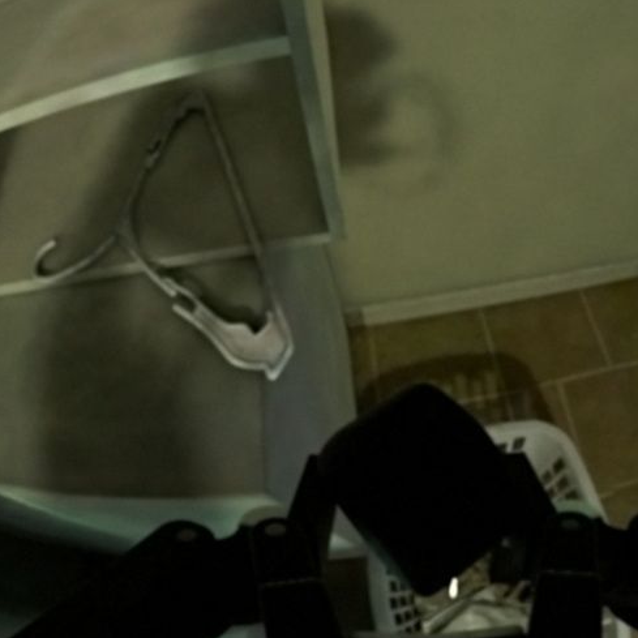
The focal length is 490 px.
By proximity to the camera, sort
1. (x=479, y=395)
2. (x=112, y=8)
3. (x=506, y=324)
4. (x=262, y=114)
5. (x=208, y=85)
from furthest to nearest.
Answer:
(x=506, y=324), (x=479, y=395), (x=208, y=85), (x=262, y=114), (x=112, y=8)

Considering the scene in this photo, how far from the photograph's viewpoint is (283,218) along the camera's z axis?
427mm

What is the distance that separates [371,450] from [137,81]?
276mm

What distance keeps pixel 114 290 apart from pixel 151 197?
4.22 inches

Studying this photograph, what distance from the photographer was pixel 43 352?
41.6cm

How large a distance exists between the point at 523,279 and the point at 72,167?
1.075 metres

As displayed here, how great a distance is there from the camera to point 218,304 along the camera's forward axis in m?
0.408

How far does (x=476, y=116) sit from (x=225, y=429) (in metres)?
0.690

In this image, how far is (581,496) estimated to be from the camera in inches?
29.58

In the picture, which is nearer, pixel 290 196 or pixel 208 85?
pixel 290 196

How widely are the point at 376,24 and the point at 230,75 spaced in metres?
0.234

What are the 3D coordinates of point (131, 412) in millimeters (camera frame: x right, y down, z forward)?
(-151, 78, 369)

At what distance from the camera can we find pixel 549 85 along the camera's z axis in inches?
27.50

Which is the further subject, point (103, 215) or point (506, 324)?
point (506, 324)

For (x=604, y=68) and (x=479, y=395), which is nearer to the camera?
(x=604, y=68)

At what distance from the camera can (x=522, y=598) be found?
842mm

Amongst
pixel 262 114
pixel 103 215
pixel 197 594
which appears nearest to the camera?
pixel 197 594

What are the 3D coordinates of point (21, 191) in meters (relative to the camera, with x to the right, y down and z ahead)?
(-0.392, -0.147, 0.538)

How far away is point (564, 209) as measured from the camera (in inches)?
38.06

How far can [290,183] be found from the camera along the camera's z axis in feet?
1.477

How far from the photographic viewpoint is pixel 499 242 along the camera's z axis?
105.6 cm

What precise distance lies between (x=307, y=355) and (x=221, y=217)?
0.719ft

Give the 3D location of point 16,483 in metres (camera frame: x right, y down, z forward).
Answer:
(-0.262, 0.148, 0.352)
